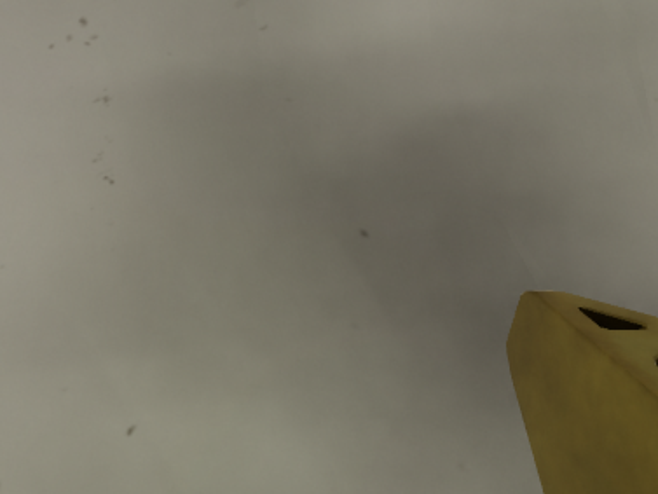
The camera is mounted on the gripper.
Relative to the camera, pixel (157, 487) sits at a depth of eighteen centimetres.
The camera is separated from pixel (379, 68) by twenty centimetres.
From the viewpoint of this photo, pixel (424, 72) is twenty centimetres away.
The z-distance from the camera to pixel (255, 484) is eighteen centimetres.
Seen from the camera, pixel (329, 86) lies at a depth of twenty centimetres.
